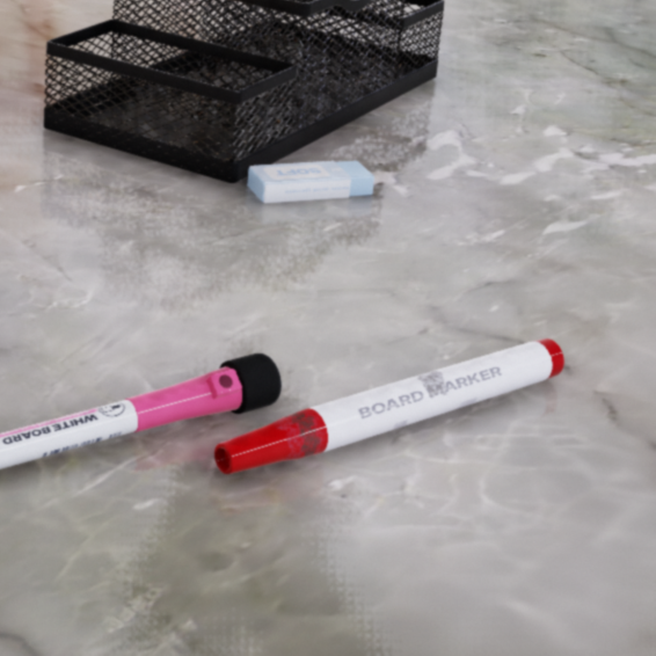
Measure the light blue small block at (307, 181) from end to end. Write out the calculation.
True size ≈ 5.4 cm
Opposite edges: (246, 185), (374, 177)
Apparent size = √((374 − 246)² + (185 − 177)²) = 128 px
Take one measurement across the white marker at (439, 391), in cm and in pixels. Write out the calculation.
True size ≈ 1.4 cm
Opposite edges: (433, 371), (446, 412)
Apparent size = √((446 − 433)² + (412 − 371)²) = 43 px
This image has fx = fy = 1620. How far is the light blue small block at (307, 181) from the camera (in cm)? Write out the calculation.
Depth = focal length × true size / apparent size = 1620 × 5.4 / 128 = 68.3 cm
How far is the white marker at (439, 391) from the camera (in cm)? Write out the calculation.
Depth = focal length × true size / apparent size = 1620 × 1.4 / 43 = 52.7 cm
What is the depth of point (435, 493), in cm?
47.3
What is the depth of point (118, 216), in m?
0.648
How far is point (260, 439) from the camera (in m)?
0.471
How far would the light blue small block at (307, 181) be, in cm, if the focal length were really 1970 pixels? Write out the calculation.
Depth = focal length × true size / apparent size = 1970 × 5.4 / 128 = 83.1 cm
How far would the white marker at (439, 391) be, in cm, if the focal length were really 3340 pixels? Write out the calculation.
Depth = focal length × true size / apparent size = 3340 × 1.4 / 43 = 108.7 cm
